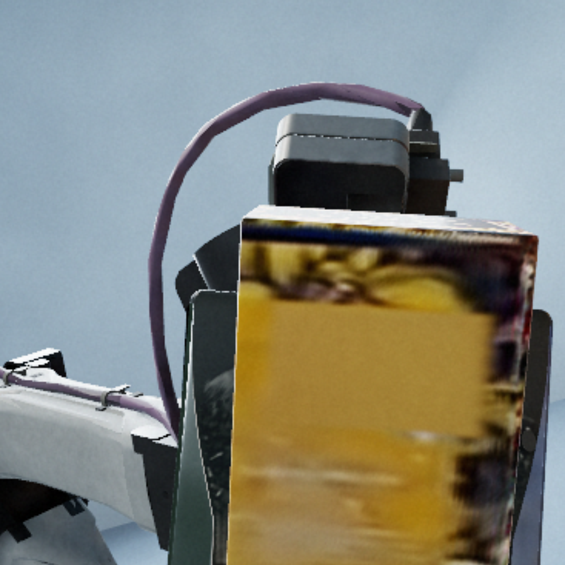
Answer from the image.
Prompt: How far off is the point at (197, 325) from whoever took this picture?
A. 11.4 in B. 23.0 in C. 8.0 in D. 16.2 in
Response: A. 11.4 in

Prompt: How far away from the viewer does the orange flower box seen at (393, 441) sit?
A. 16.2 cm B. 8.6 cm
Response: A. 16.2 cm

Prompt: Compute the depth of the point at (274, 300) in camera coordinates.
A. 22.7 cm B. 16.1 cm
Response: B. 16.1 cm

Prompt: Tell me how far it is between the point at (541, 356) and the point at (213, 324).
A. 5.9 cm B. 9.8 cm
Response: B. 9.8 cm

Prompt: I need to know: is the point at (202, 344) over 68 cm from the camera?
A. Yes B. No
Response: B. No

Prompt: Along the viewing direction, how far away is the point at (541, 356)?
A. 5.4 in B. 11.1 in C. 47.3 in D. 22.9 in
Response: B. 11.1 in

